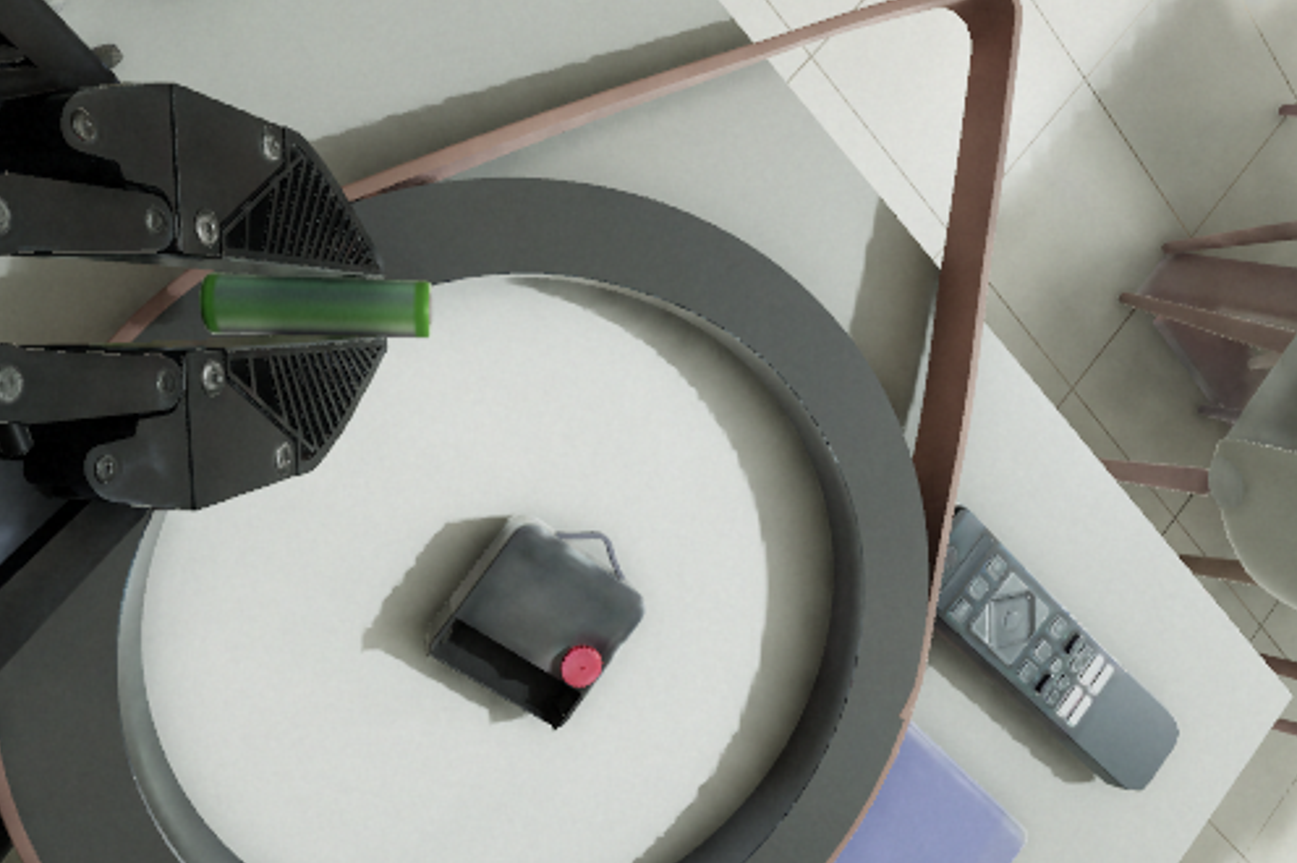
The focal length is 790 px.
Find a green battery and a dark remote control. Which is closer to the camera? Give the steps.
Green battery: pixel (359, 304), depth ≈ 18.4 cm
Dark remote control: pixel (1062, 681), depth ≈ 36.8 cm
Comparison: 18.4 < 36.8
Closer: green battery
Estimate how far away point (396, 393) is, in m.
0.263
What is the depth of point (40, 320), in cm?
24.1
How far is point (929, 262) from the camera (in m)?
0.340
